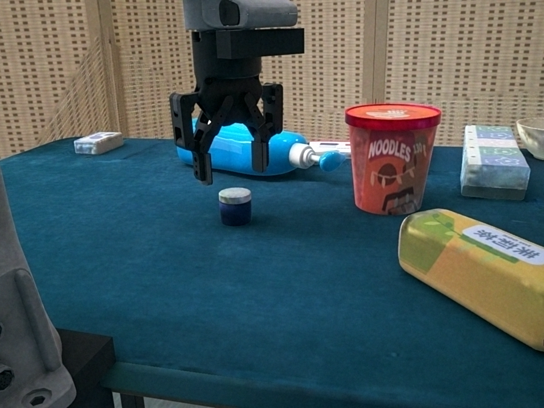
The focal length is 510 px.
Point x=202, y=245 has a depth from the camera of 56.5 cm.
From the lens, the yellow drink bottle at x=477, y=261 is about 40.0 cm away.
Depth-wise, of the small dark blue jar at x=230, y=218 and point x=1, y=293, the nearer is point x=1, y=293.
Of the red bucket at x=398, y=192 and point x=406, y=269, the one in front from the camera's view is point x=406, y=269.
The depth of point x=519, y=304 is 37.1 cm.
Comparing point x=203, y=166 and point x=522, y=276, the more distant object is point x=203, y=166.
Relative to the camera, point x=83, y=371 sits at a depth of 33.7 cm.
